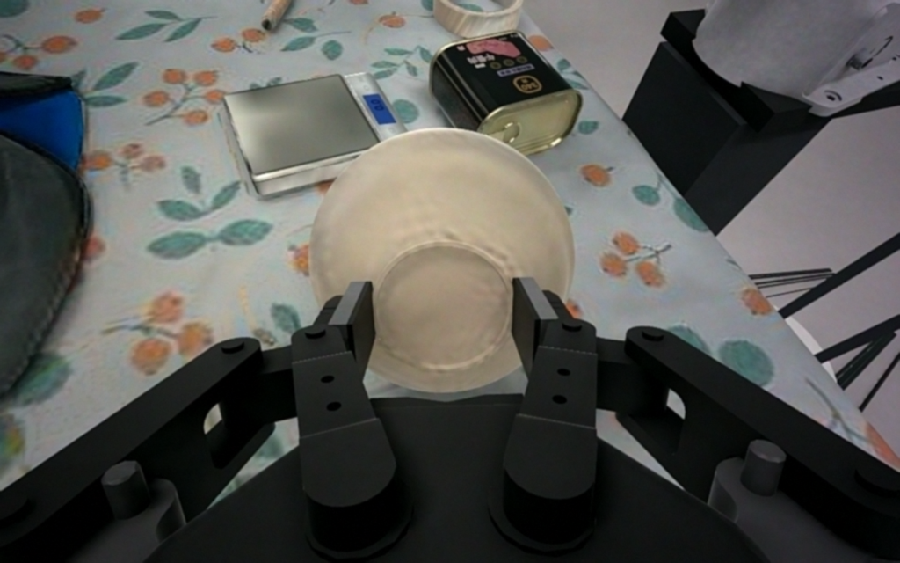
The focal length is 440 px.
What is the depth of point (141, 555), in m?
0.063
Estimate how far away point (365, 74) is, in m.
0.389
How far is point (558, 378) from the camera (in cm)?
8.1
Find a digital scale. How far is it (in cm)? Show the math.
Position in the image: (277, 132)
Edge pixels: (239, 146), (392, 107)
Span in pixels = sqrt((392 - 239)^2 + (146 - 107)^2) = 158 px
Real span: about 12.5 cm
Distance = focal length * real span / span in pixels = 440 * 12.5 / 158 = 34.8 cm
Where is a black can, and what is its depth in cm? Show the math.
Position in the image: (530, 91)
Edge pixels: (451, 41), (553, 147)
Span in pixels = sqrt((553 - 451)^2 + (147 - 41)^2) = 147 px
Real span: about 11.9 cm
Distance = focal length * real span / span in pixels = 440 * 11.9 / 147 = 35.6 cm
